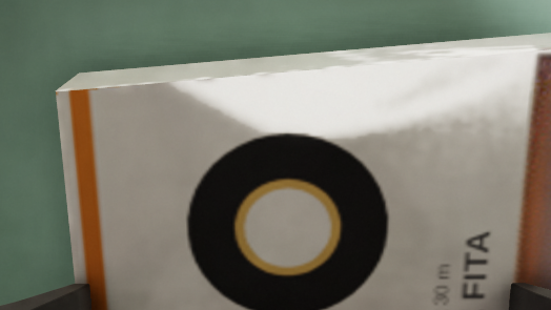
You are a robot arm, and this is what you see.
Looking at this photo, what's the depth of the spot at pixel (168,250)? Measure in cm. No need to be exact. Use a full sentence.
Along the camera's viewing axis, the spot at pixel (168,250) is 16 centimetres out.
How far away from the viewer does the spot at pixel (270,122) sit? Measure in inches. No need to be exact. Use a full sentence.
The camera is separated from the spot at pixel (270,122) by 6 inches.
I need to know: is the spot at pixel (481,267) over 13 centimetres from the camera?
Yep
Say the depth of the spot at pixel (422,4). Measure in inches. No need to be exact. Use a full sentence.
The spot at pixel (422,4) has a depth from the camera of 7 inches.
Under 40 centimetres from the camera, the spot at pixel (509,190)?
Yep
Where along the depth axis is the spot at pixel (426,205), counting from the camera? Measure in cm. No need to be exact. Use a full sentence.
Looking through the camera, the spot at pixel (426,205) is about 15 centimetres away.
